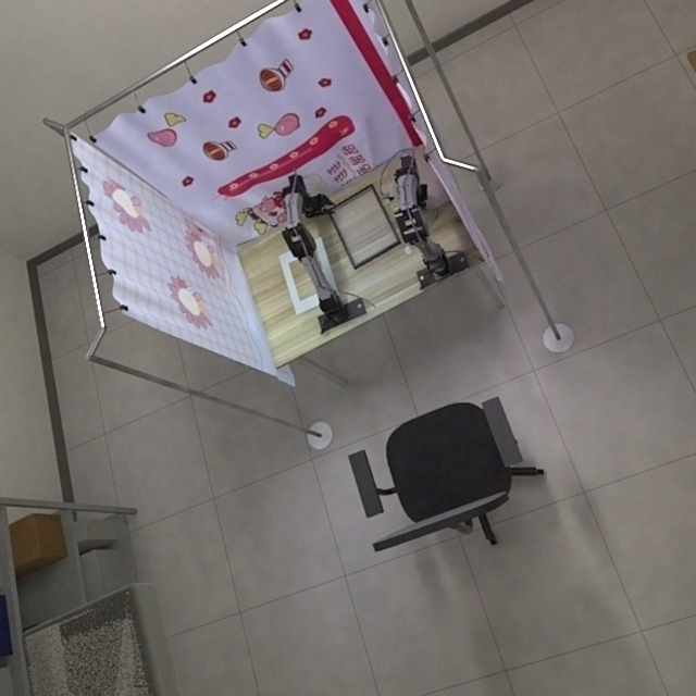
**Work out how far the white mat insert located at (286, 257) is from the camera's viewpoint.**
around 3.34 meters

**Compute the depth of the office chair located at (477, 450) in camera coordinates.**
around 3.08 meters

**how about the white booth curtain located at (193, 276), is it farther than 5.2 meters from the camera
Reply YES or NO.**
NO

